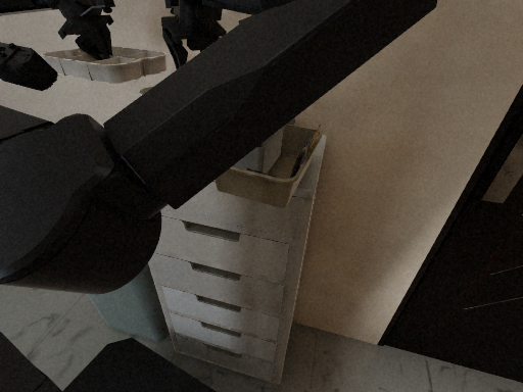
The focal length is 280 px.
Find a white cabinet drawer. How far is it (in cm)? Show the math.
Pixel: (259, 328)
Endpoints: (164, 296), (277, 328)
Span in pixels = √((277 − 164)² + (328 − 296)²) = 117 px
Actual span ≈ 41.6 cm
Depth = focal length × actual span ÷ span in pixels = 280 × 41.6 ÷ 117 = 99.6 cm
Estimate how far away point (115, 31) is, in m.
0.83
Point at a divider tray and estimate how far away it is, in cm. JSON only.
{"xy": [82, 62], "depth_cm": 56.4}
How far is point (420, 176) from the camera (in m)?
0.83
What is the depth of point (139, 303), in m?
1.13
